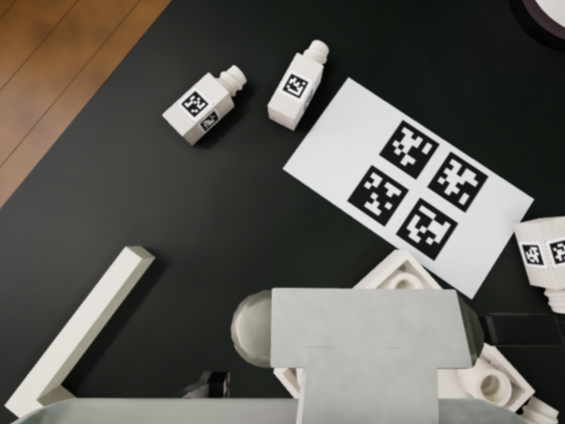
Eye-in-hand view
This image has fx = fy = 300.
hey which is further back, the spot at pixel x=292, y=53 or the spot at pixel x=67, y=78
[A] the spot at pixel x=292, y=53 [B] the spot at pixel x=67, y=78
-> B
Is the white threaded block at x=207, y=113 less than 19 in out from the lens?
[A] No [B] Yes
-> B
Guess how far the spot at pixel x=462, y=357 is from the lens.
[A] 1.9 in [B] 3.6 in
-> B
Tell me the distance from the camera to the spot at pixel x=230, y=130.
[A] 12.5 in [B] 5.8 in
-> A
Distance of the spot at pixel x=327, y=12 from camera < 8 in?
[A] Yes [B] No
-> B
Can you estimate how far the spot at pixel x=250, y=47 is from the white threaded block at x=207, y=113?
[A] 1.8 in [B] 4.0 in [C] 0.8 in [D] 0.4 in
-> B
What's the distance from my viewpoint to the spot at pixel x=250, y=47?
[A] 9.0 in [B] 12.9 in
-> B
